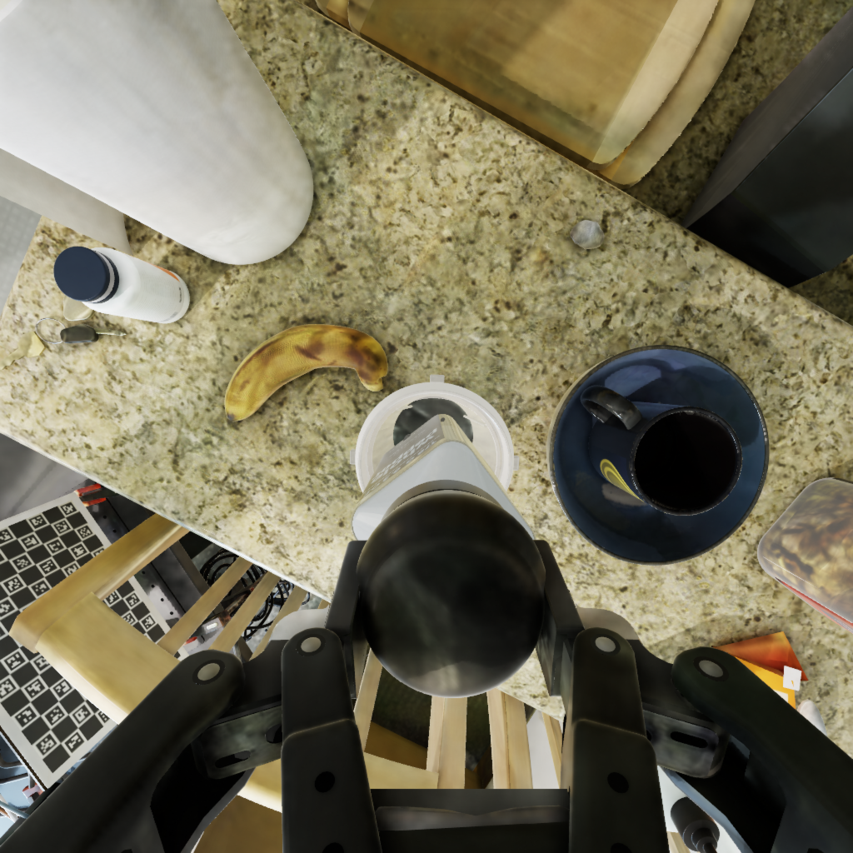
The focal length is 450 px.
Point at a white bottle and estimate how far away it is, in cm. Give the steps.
Pixel: (144, 288)
Edge pixels: (133, 318), (143, 260)
Apparent size = sqrt((143 - 133)**2 + (318 - 260)**2) = 59 px
Real size ~ 4.8 cm
Depth = focal length * real size / apparent size = 450 * 4.8 / 59 = 36.6 cm
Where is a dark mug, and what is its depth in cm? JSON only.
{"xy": [649, 449], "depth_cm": 42.7}
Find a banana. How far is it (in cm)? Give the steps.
Pixel: (266, 368)
Edge pixels: (230, 381), (382, 348)
Apparent size = sqrt((382 - 230)**2 + (381 - 348)**2) = 156 px
Real size ~ 14.2 cm
Depth = focal length * real size / apparent size = 450 * 14.2 / 156 = 41.0 cm
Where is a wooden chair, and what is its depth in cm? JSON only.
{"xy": [59, 632], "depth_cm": 40.9}
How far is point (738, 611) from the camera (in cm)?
46.2
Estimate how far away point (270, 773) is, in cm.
42.4
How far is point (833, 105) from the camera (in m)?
0.344
